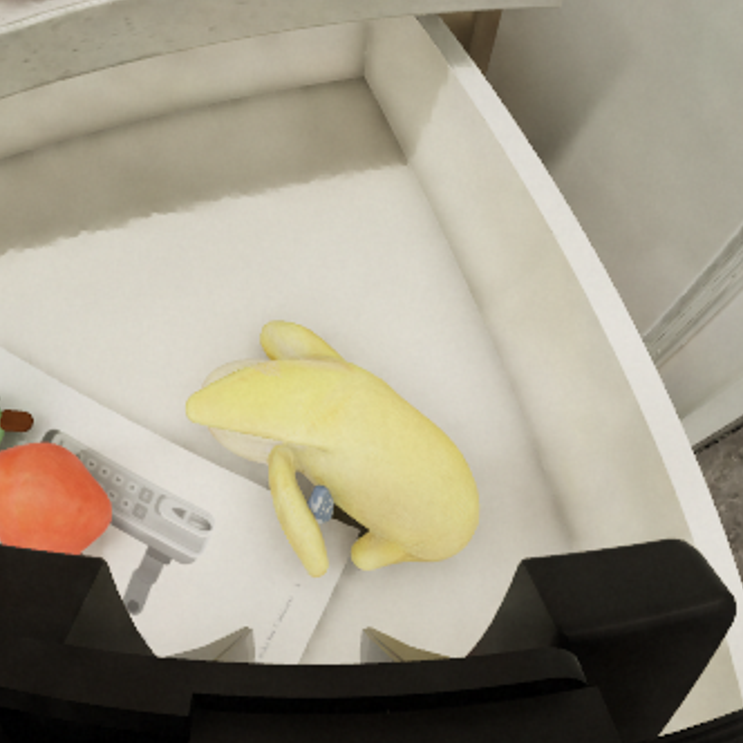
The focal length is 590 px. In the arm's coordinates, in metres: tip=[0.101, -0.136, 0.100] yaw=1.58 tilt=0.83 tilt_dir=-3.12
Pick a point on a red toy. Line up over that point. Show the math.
Red toy: pixel (48, 502)
Going straight down, the gripper lands at: (310, 628)
Offset right in the image ≈ -0.098 m
Offset up in the image ≈ 0.042 m
Image right, in the arm's axes = (cos(yaw), sin(yaw)) = (cos(1.58), sin(1.58)) = (-0.009, 1.000)
Image up, in the arm's axes = (-sin(yaw), cos(yaw)) = (-1.000, -0.009)
Move = offset right × image right + offset up × image up = -0.098 × (-0.009, 1.000) + 0.042 × (-1.000, -0.009) = (-0.041, -0.098) m
New position = tip + move = (0.101, -0.136) + (-0.041, -0.098) = (0.060, -0.234) m
Distance to move = √((-0.041)² + (-0.098)²) = 0.106 m
Lined up already (within 0.02 m)? 0.106 ≥ 0.02, so no
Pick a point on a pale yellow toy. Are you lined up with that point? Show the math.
Pale yellow toy: pixel (352, 444)
Going straight down, the gripper lands at: (310, 628)
Offset right in the image ≈ 0.015 m
Offset up in the image ≈ 0.068 m
Image right, in the arm's axes = (cos(yaw), sin(yaw)) = (cos(1.58), sin(1.58)) = (-0.009, 1.000)
Image up, in the arm's axes = (-sin(yaw), cos(yaw)) = (-1.000, -0.009)
Move = offset right × image right + offset up × image up = 0.015 × (-0.009, 1.000) + 0.068 × (-1.000, -0.009) = (-0.068, 0.014) m
New position = tip + move = (0.101, -0.136) + (-0.068, 0.014) = (0.033, -0.122) m
Distance to move = √((-0.068)² + 0.014²) = 0.069 m
Lined up (within 0.02 m)? 0.069 ≥ 0.02, so no
